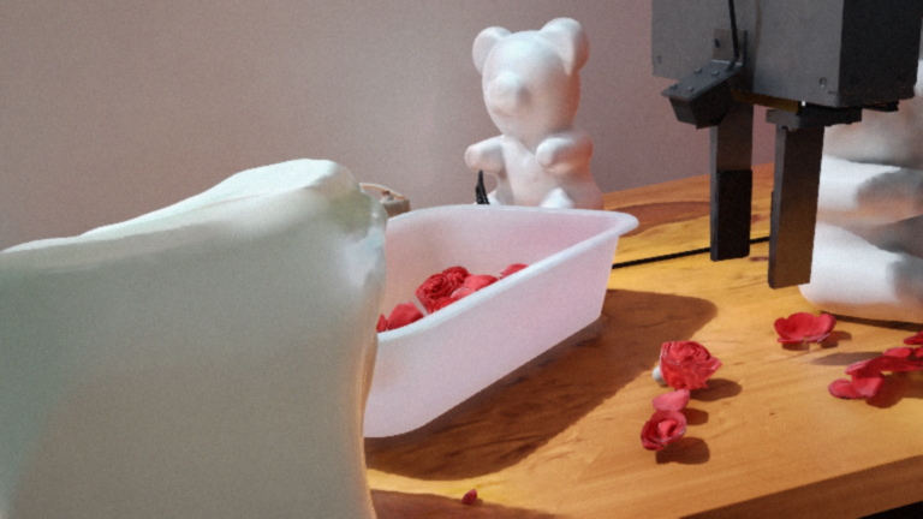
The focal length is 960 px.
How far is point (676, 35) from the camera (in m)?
0.544
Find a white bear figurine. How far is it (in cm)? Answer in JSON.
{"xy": [546, 105], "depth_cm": 90.6}
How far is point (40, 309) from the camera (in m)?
0.332
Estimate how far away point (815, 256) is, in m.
0.620
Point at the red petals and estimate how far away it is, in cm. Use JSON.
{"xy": [793, 334], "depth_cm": 59.6}
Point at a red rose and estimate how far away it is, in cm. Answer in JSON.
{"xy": [695, 362], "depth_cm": 52.9}
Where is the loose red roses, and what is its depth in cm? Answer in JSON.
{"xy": [859, 386], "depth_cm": 50.0}
